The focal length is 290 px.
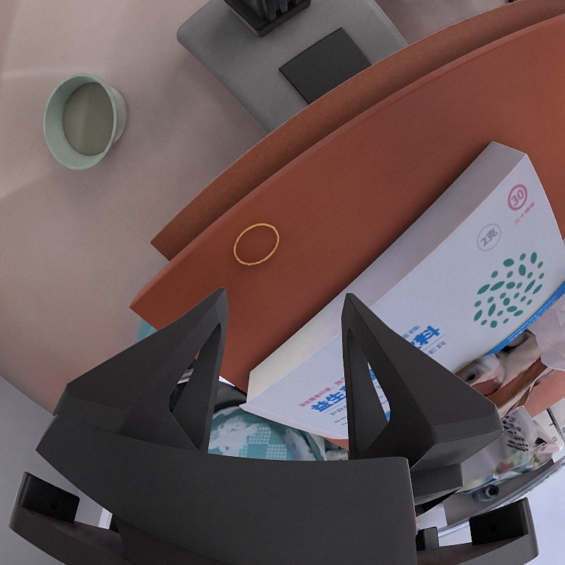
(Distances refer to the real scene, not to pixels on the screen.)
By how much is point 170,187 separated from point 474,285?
101.2 centimetres

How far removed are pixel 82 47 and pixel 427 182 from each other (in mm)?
1208

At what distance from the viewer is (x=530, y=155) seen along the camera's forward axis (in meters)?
0.134

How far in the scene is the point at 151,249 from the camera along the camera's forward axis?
110.0cm

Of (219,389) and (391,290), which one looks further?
(219,389)

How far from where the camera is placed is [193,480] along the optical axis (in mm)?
36

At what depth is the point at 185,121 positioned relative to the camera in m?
0.804

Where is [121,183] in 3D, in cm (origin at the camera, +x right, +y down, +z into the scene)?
(-61.5, -37.9, 92.7)

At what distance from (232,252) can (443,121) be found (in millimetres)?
163

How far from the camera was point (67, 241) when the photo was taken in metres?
1.074

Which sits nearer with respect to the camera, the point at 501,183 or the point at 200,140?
the point at 501,183

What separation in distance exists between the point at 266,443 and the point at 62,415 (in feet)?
2.405

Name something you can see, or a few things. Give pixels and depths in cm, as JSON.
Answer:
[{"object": "pale green bucket", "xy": [81, 124], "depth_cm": 71.2}]

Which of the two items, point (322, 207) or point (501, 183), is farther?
point (322, 207)

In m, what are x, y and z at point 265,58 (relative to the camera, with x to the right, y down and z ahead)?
(-0.041, -0.548, 0.547)

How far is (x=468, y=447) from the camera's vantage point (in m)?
0.044

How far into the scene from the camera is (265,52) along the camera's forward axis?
1.765 ft

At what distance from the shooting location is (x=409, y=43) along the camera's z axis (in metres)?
0.616
